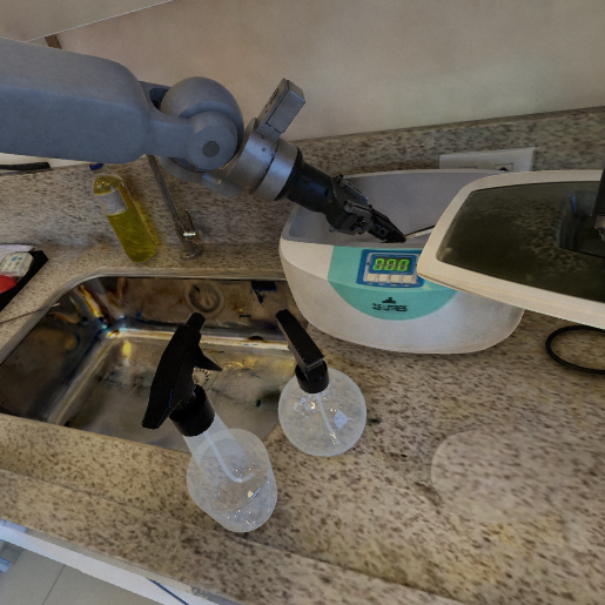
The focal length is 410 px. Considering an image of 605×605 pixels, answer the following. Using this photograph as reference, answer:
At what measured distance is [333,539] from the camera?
415 mm

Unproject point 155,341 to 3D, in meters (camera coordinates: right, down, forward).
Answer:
(-0.344, 0.088, 0.918)

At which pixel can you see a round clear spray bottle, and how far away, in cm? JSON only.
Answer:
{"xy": [316, 424], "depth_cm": 42.4}

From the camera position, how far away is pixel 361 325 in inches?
19.85

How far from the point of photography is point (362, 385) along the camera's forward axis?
1.757 ft

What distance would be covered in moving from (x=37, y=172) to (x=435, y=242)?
33.32 inches

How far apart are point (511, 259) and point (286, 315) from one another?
0.666 feet

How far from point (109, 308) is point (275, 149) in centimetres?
64.6

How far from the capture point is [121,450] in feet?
1.70

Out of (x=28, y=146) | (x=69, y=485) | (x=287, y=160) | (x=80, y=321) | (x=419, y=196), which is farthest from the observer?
(x=80, y=321)

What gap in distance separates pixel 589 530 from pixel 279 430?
0.993 feet

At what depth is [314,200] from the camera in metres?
0.49

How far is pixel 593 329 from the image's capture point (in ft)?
1.77

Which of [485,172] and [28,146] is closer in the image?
[28,146]

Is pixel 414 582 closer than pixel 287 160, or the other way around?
pixel 414 582

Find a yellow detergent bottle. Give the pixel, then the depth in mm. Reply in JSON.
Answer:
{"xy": [139, 235], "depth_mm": 788}

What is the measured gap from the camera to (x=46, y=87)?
1.044 ft

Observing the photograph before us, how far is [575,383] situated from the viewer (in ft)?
1.63

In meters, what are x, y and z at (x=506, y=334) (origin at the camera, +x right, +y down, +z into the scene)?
(0.227, 0.035, 0.499)
